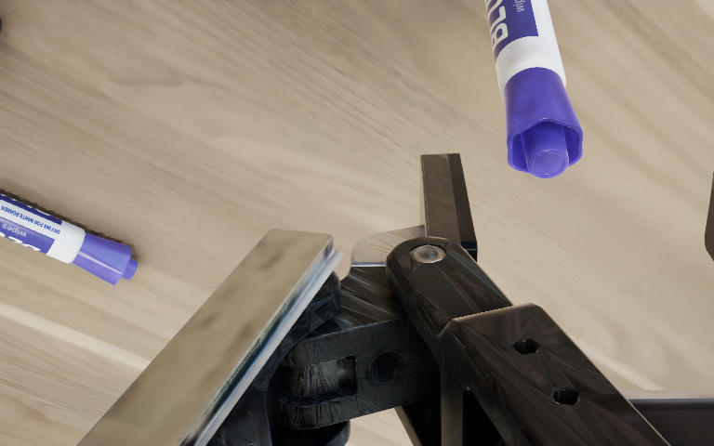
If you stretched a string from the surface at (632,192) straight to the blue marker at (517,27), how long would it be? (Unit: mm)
175 mm
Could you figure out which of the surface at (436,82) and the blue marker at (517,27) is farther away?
the surface at (436,82)
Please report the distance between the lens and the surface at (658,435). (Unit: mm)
79 mm
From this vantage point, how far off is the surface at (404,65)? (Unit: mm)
333 mm
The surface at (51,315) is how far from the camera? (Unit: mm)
455 mm
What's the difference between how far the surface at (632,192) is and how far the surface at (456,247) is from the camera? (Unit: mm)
262 mm
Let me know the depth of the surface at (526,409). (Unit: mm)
83 mm
